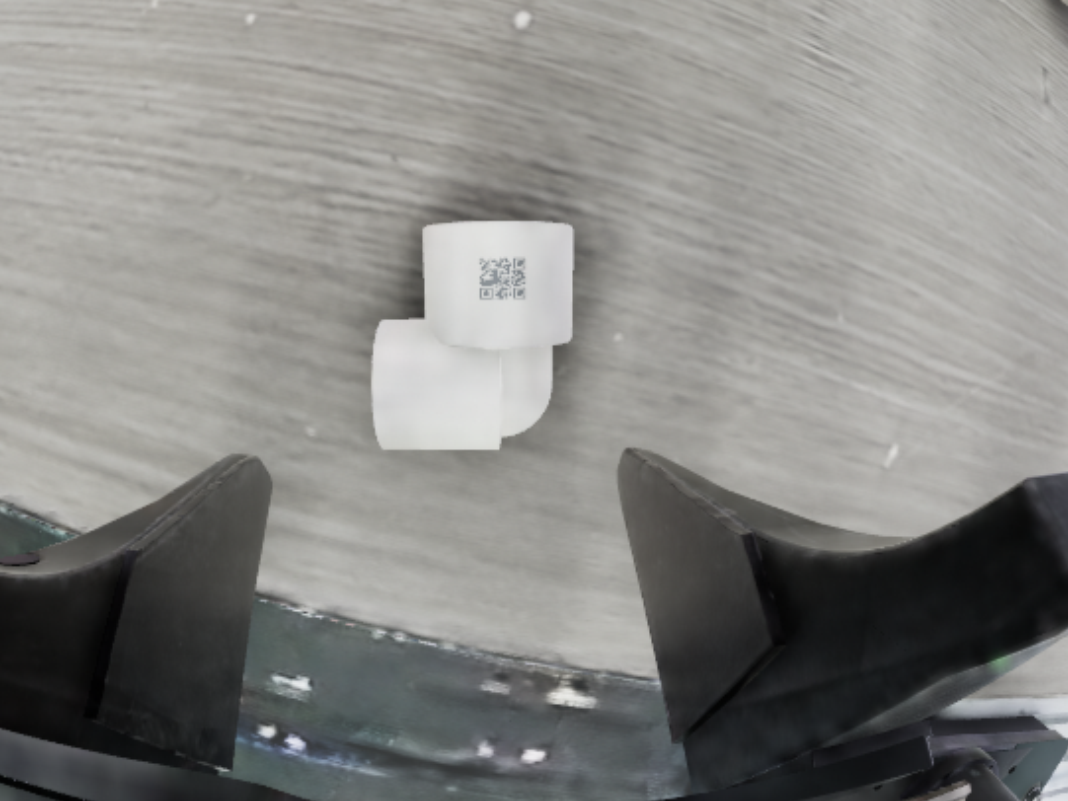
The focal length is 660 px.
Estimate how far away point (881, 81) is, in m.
0.175
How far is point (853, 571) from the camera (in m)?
0.062
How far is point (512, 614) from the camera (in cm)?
20.0
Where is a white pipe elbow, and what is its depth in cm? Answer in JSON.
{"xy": [417, 395], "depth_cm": 15.3}
